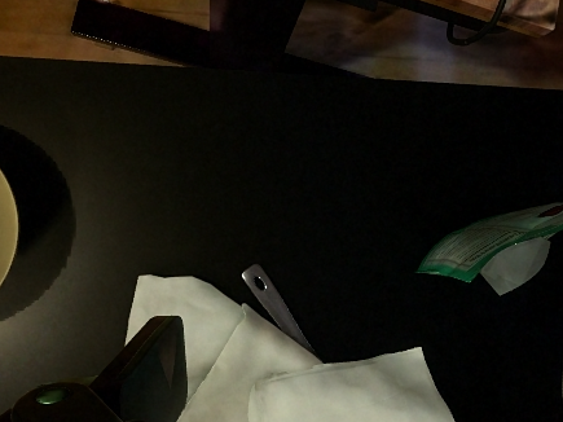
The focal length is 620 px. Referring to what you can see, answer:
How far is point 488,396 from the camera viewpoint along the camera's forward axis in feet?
1.94

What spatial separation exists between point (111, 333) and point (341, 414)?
206 millimetres

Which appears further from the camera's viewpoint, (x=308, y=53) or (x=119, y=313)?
(x=308, y=53)

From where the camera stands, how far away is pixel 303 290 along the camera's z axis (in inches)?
22.53

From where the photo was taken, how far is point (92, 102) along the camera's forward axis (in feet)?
1.82

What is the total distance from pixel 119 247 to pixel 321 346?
0.20 metres

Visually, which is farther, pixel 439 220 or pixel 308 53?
pixel 308 53

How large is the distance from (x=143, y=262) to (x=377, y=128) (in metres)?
0.24

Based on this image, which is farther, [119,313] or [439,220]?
[439,220]

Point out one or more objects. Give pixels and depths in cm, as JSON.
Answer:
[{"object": "metal utensil", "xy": [271, 304], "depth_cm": 56.3}, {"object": "snack pouch", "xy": [498, 238], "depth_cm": 46.1}]

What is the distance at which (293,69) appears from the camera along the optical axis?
4.116 feet

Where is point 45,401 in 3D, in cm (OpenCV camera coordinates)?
(-3.5, 2.9, 9.9)

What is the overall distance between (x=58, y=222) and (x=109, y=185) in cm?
5.0

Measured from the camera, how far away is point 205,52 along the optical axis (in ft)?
4.06

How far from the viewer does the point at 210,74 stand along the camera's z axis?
568 millimetres

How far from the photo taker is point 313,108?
0.58m

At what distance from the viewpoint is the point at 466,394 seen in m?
0.59

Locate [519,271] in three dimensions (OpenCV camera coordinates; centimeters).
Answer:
(15.6, 4.0, 39.4)
